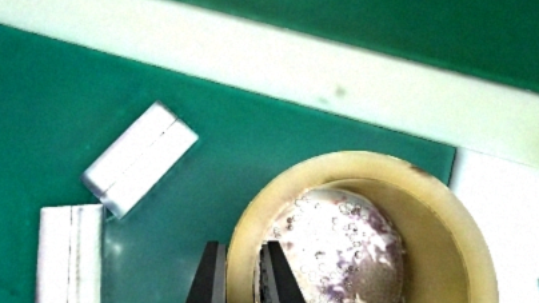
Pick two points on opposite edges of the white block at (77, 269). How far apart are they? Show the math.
Actual size ≈ 3.7 cm
Edges: (37, 268), (104, 270)
Apparent size = √((104 − 37)² + (270 − 268)²) = 67 px
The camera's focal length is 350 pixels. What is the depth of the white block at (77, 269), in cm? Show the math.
Depth = focal length × actual size ÷ apparent size = 350 × 3.7 ÷ 67 = 19.3 cm
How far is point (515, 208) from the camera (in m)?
0.203
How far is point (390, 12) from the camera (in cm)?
23.7
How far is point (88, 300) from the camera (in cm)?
18.9
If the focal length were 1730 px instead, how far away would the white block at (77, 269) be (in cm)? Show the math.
Depth = focal length × actual size ÷ apparent size = 1730 × 3.7 ÷ 67 = 95.5 cm
